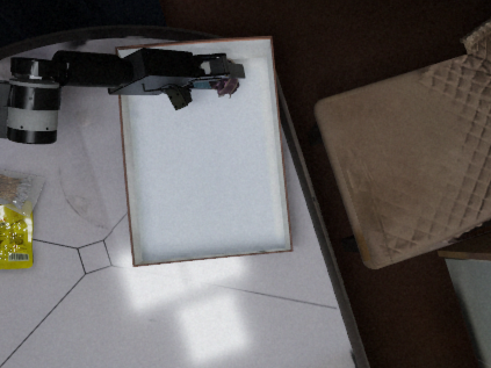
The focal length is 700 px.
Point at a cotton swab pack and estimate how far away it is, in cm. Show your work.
Location: (22, 194)
Opposite edges: (15, 211), (22, 174)
Size in pixels = √((22 - 15)² + (211 - 174)²) = 38 px
Actual size ≈ 6.2 cm
Depth = focal length × actual size / size in pixels = 700 × 6.2 / 38 = 114.2 cm
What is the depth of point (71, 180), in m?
1.177
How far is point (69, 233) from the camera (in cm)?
117.0
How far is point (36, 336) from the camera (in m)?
1.153
